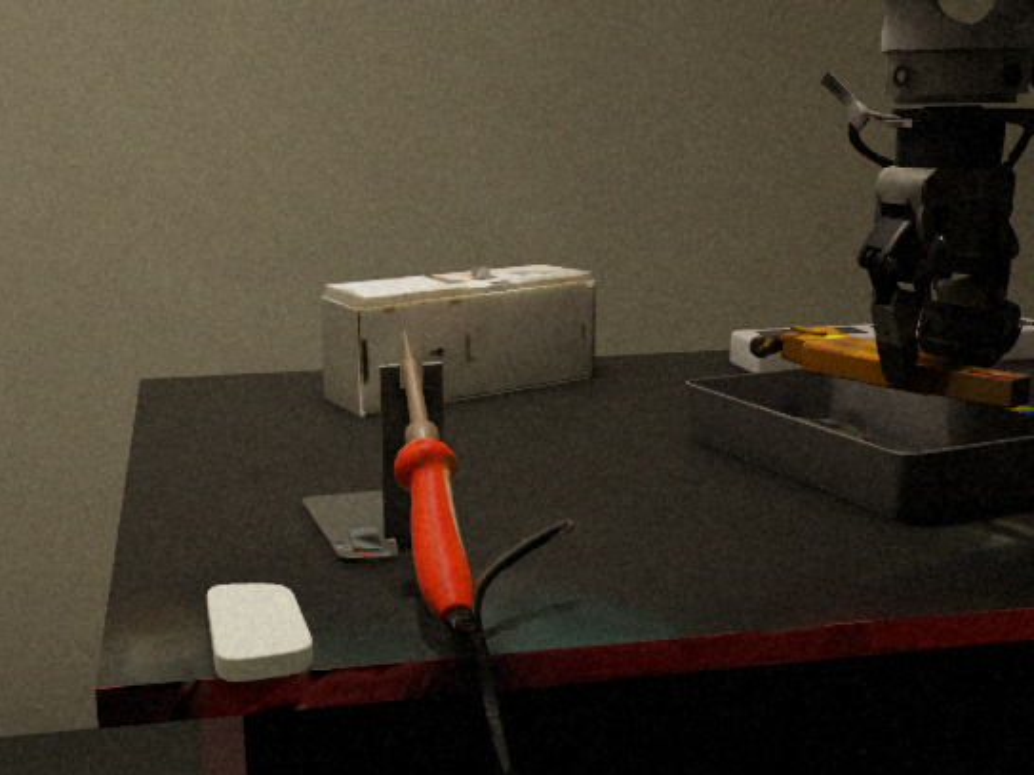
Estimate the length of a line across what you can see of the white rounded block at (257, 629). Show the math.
Actual size ≈ 4.0 cm
Opposite edges: (211, 636), (306, 623)
Apparent size = √((306 - 211)² + (636 - 623)²) = 96 px
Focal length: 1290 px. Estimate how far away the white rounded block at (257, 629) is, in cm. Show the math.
Depth = focal length · actual size / apparent size = 1290 · 4.0 / 96 = 53.8 cm
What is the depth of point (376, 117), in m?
2.031
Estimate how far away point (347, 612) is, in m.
0.586
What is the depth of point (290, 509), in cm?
73.6
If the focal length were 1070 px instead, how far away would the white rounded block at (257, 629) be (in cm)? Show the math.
Depth = focal length · actual size / apparent size = 1070 · 4.0 / 96 = 44.6 cm
